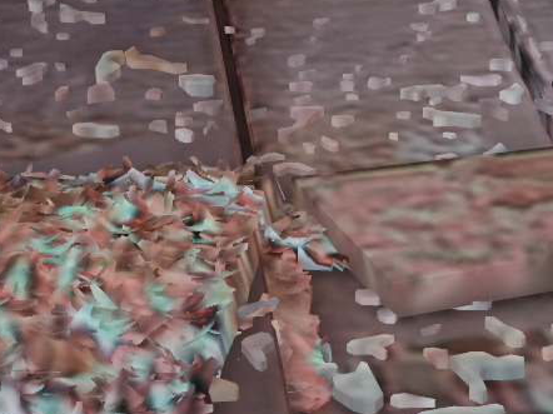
Comparing point (26, 193) with point (541, 114), the nearer to the camera is point (26, 193).
Comparing point (486, 255) with point (244, 111), the nearer to the camera is point (486, 255).
Comparing point (398, 169) with point (315, 405), the nearer to the camera is point (315, 405).
From the look of it, the wood offcut at pixel (528, 207) is 17.2 inches from the camera.
The z-distance from the camera to point (407, 189) is 17.5 inches.
From point (407, 189) to the wood offcut at pixel (528, 207) it is 0.9 inches.
A string stretched from point (315, 405) to point (486, 255) would measure 2.0 inches.
